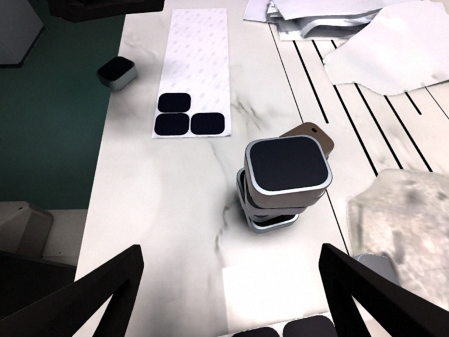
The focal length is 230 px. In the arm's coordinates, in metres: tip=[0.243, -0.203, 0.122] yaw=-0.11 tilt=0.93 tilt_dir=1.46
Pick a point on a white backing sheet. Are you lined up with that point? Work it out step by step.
White backing sheet: at (209, 57)
Spot straight below the gripper: (228, 279)
Offset right in the picture ≈ -0.040 m
Offset up in the picture ≈ 0.369 m
Picture right, in the arm's axes = (cos(yaw), sin(yaw)) = (cos(-0.11), sin(-0.11)) = (0.994, -0.110)
Picture up, in the arm's axes = (-sin(yaw), cos(yaw)) = (0.110, 0.994)
Move = offset right × picture right + offset up × picture up = -0.040 × (0.994, -0.110) + 0.369 × (0.110, 0.994) = (0.001, 0.371) m
New position = tip + move = (0.243, -0.203) + (0.001, 0.371) = (0.244, 0.168) m
Distance to move = √(0.001² + 0.371²) = 0.371 m
Lined up (within 0.02 m)? 0.371 ≥ 0.02, so no
